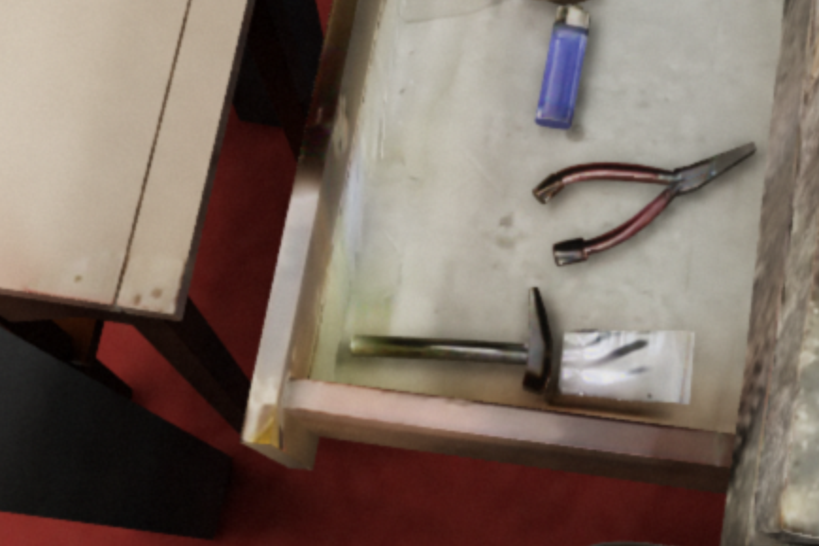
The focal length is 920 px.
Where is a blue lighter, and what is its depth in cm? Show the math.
Position in the image: (561, 99)
Edge pixels: (545, 62), (580, 69)
Apparent size = sqrt((580 - 545)^2 + (69 - 62)^2) = 36 px
Real size: about 2.3 cm
Distance from the camera = focal length * real size / apparent size = 920 * 2.3 / 36 = 58.8 cm
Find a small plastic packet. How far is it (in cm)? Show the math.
Position in the image: (635, 378)
Edge pixels: (560, 360), (692, 367)
Apparent size = sqrt((692 - 560)^2 + (367 - 360)^2) = 132 px
Real size: about 7.7 cm
Distance from the camera = focal length * real size / apparent size = 920 * 7.7 / 132 = 53.7 cm
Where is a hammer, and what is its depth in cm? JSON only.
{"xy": [533, 375], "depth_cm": 53.7}
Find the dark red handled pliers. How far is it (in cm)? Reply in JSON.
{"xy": [546, 189], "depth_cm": 57.0}
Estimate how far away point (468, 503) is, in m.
1.25
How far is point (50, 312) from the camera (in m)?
0.83
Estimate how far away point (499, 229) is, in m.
0.58
